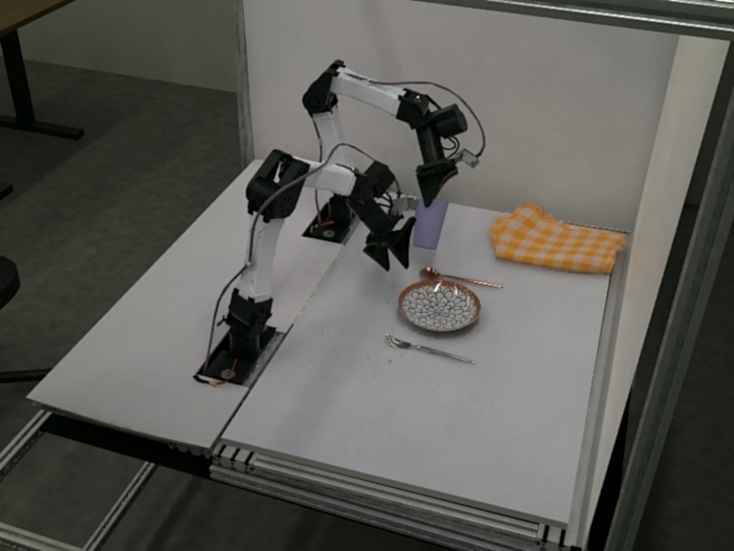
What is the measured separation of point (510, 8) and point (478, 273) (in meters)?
1.463

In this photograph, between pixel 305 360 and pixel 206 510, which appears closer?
pixel 305 360

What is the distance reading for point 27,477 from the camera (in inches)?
103.56

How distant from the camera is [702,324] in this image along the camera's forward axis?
3.360m

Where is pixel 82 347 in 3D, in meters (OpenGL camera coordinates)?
(-0.638, -0.162, -1.951)

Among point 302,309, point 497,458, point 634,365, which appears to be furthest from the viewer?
point 302,309

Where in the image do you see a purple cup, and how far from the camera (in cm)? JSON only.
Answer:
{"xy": [428, 221], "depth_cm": 218.2}

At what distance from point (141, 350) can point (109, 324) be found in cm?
13.2

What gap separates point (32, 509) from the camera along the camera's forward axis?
2.532m

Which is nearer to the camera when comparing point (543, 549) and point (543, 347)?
point (543, 549)

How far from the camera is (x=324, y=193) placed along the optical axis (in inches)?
100.92

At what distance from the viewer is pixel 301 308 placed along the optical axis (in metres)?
2.094

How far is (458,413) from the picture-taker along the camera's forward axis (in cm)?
181.4

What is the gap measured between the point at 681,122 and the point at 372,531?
1607mm

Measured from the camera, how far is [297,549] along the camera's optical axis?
2.440 meters

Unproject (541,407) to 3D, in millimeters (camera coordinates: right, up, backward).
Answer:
(369, -278, -1838)

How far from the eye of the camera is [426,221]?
7.163 ft

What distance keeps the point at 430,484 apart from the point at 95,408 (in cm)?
70.5

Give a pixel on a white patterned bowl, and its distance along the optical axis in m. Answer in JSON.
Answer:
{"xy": [427, 306], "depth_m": 2.111}
